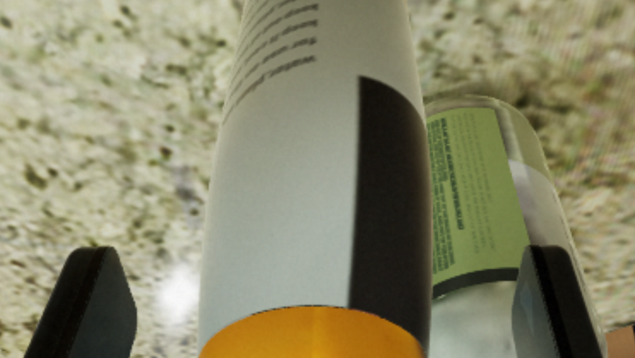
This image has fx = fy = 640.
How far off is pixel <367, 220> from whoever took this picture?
3.6 inches

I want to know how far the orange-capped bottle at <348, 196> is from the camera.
3.7 inches

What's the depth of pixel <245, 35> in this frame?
5.5 inches

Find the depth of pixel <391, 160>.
3.9 inches

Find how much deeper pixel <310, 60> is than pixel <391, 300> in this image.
1.0 inches

